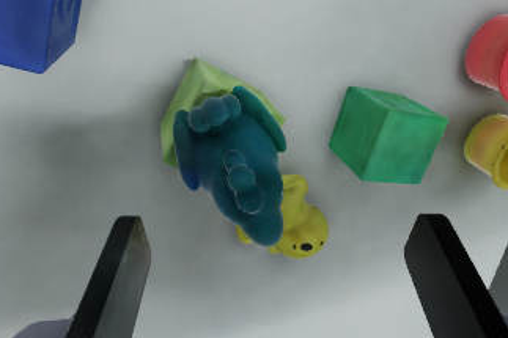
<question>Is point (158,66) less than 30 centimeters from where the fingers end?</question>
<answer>Yes</answer>
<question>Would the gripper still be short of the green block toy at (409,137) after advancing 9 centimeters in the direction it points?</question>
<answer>Yes</answer>
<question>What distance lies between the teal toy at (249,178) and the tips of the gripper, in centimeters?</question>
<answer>2.9 centimeters</answer>
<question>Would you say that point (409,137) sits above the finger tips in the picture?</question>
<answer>Yes</answer>
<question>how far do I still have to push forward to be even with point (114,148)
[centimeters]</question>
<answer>11.5 centimeters</answer>
